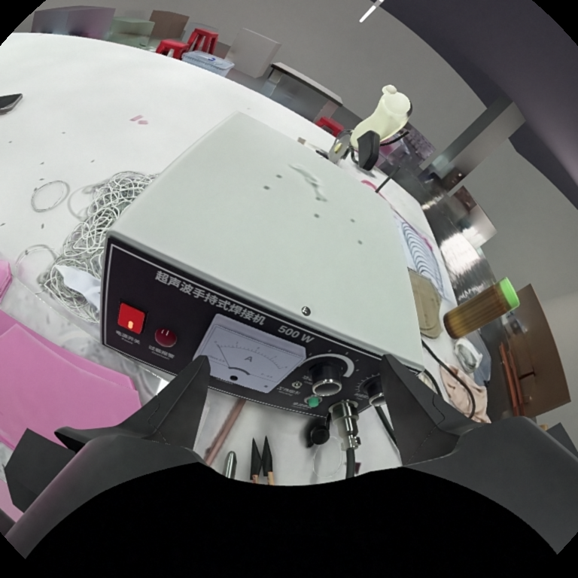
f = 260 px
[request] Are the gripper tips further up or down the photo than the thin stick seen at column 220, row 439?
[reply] The gripper tips are further up in the photo.
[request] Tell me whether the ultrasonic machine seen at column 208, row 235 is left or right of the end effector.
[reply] Left, judging by the image.
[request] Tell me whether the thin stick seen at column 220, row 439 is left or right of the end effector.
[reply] Left, judging by the image.
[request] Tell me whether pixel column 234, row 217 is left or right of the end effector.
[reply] Left, judging by the image.
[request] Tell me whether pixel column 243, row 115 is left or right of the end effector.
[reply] Left, judging by the image.
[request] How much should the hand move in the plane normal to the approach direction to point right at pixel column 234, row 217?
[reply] Go 4.1 cm left and 5.2 cm up.
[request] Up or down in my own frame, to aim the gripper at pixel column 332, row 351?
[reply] The gripper should go down.
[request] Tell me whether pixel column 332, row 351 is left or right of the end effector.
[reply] Right, judging by the image.
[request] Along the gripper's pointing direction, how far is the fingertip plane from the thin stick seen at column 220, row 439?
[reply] Approximately 1.9 cm.
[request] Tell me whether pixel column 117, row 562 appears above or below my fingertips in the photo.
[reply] Pixel column 117, row 562 appears below the fingertips in the photo.
